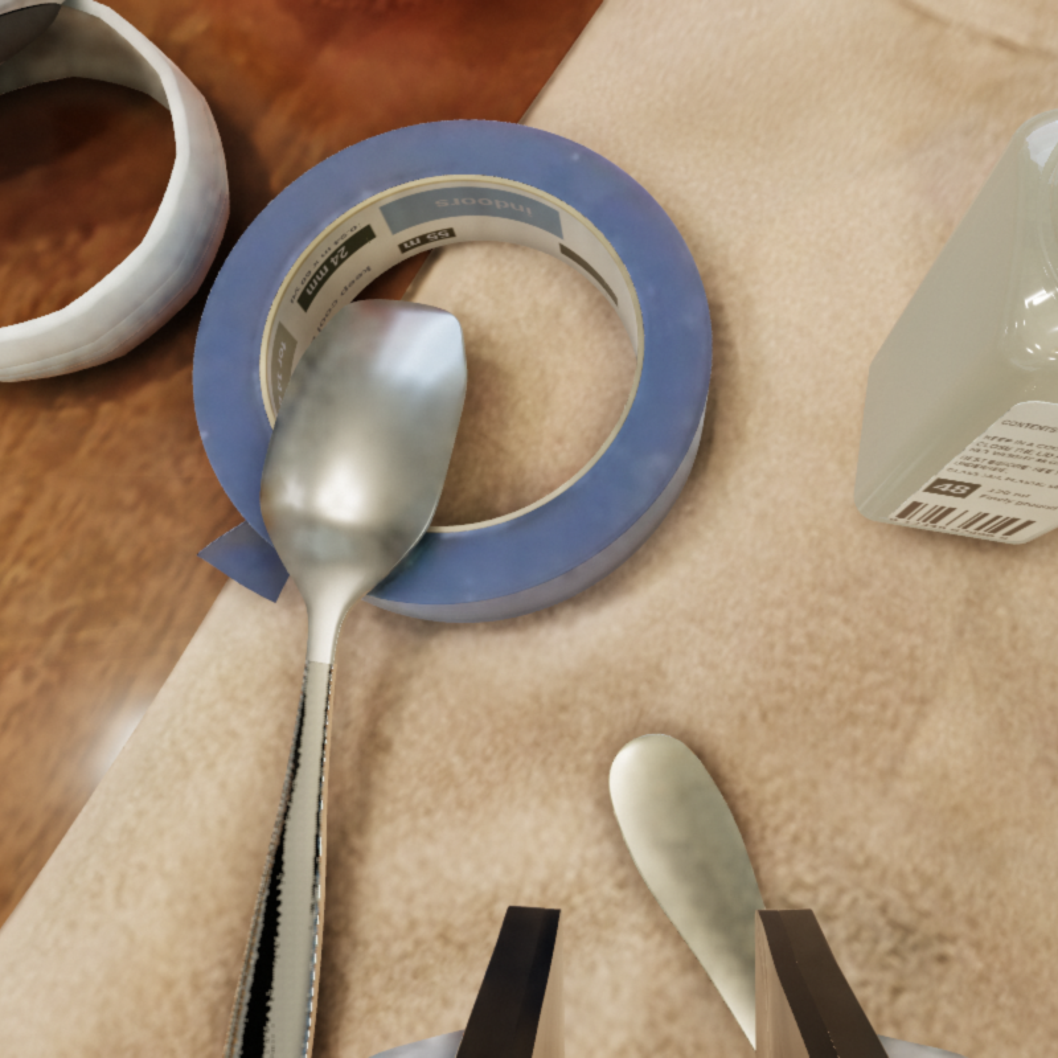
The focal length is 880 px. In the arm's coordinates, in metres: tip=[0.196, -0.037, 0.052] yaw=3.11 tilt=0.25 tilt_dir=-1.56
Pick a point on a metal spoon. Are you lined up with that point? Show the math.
Metal spoon: at (390, 429)
Going straight down, the gripper lands at: (652, 892)
Offset right in the image ≈ -0.050 m
Offset up in the image ≈ 0.087 m
Image right, in the arm's axes = (cos(yaw), sin(yaw)) = (cos(3.11), sin(3.11)) = (-1.000, 0.032)
Image up, in the arm's axes = (-sin(yaw), cos(yaw)) = (-0.032, -1.000)
Move = offset right · image right + offset up · image up = -0.050 · (-1.000, 0.032) + 0.087 · (-0.032, -1.000) = (0.047, -0.089) m
Goal = tip + move = (0.196, -0.037) + (0.047, -0.089) = (0.243, -0.126) m
Distance to move = √(0.047² + (-0.089)²) = 0.101 m
Lined up (within 0.02 m)? 0.101 ≥ 0.02, so no
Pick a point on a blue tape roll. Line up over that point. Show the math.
Blue tape roll: at (292, 269)
Going straight down, the gripper lands at: (652, 892)
Offset right in the image ≈ -0.076 m
Offset up in the image ≈ 0.127 m
Image right, in the arm's axes = (cos(yaw), sin(yaw)) = (cos(3.11), sin(3.11)) = (-1.000, 0.032)
Image up, in the arm's axes = (-sin(yaw), cos(yaw)) = (-0.032, -1.000)
Move = offset right · image right + offset up · image up = -0.076 · (-1.000, 0.032) + 0.127 · (-0.032, -1.000) = (0.072, -0.129) m
Goal = tip + move = (0.196, -0.037) + (0.072, -0.129) = (0.268, -0.166) m
Distance to move = √(0.072² + (-0.129)²) = 0.148 m
Already lined up (within 0.02 m)? 0.148 ≥ 0.02, so no
